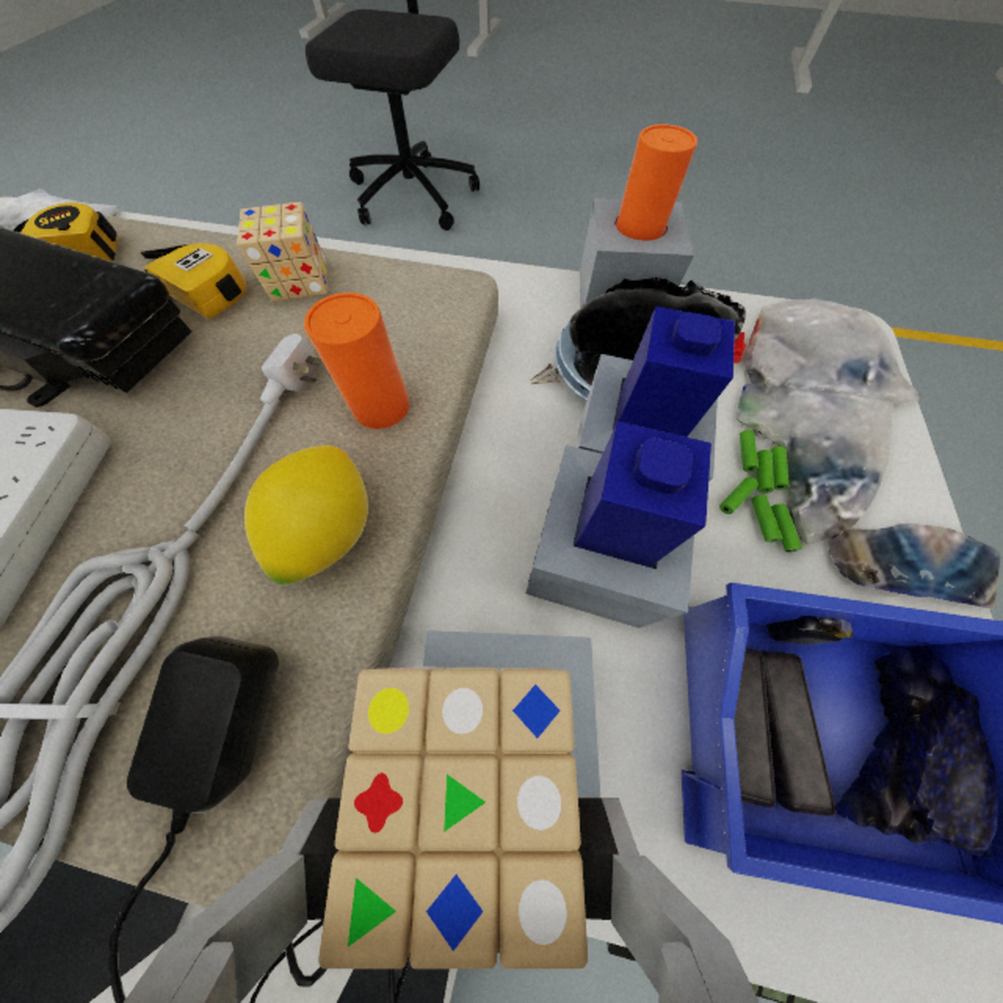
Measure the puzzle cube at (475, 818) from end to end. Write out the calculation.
True span ≈ 5.6 cm
Endpoints: (338, 818), (579, 818)
Span in the image = 579 - 338 = 241 px
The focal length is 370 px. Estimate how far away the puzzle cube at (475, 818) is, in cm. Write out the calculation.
Depth = focal length * true span / span in the image = 370 * 5.6 / 241 = 8.6 cm
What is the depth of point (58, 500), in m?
0.264
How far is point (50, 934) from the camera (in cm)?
46.8
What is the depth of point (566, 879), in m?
0.082
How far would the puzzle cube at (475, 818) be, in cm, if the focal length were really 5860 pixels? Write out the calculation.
Depth = focal length * true span / span in the image = 5860 * 5.6 / 241 = 136.2 cm
